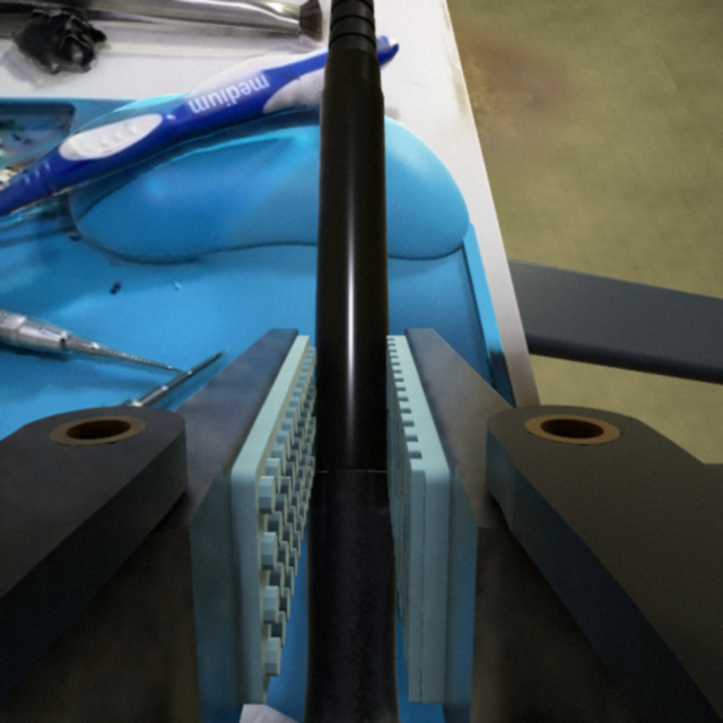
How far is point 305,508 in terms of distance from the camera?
0.090m

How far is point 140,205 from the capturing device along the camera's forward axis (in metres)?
0.202

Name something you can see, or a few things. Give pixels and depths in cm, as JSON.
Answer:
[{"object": "silver screwdriver", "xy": [14, 327], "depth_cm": 17.8}]

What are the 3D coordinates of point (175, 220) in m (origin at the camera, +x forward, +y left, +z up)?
(0.203, 0.055, 0.042)

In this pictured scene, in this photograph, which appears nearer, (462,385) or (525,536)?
(525,536)

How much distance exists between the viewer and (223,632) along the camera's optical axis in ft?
0.168

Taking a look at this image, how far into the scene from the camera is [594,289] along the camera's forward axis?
0.422 metres

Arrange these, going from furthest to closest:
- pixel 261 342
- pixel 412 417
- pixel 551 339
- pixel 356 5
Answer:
pixel 551 339 → pixel 356 5 → pixel 261 342 → pixel 412 417

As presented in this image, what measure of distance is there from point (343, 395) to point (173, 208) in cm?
11.9

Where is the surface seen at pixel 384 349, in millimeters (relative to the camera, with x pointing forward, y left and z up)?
(113, -4, 2)

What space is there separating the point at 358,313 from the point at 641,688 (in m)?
0.090

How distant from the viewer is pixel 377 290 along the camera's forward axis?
4.51 inches

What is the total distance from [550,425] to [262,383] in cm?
4.0

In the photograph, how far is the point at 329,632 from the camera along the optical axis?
100 millimetres

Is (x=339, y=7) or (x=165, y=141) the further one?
(x=165, y=141)

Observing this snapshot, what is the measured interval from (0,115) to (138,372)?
0.386 ft

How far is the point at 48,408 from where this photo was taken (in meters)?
0.178

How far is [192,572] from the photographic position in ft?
0.138
